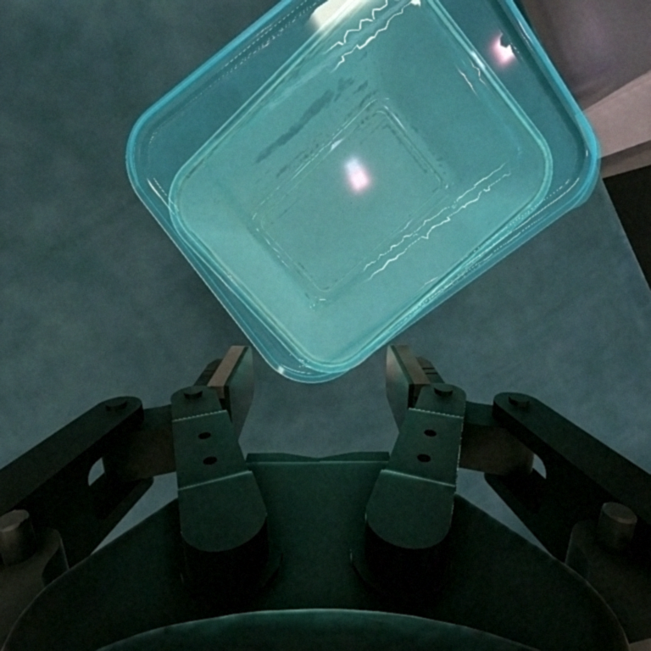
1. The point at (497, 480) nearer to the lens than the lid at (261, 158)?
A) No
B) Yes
B
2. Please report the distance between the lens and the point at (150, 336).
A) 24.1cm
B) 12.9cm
A
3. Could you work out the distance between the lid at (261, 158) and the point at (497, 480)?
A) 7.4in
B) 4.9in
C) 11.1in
B
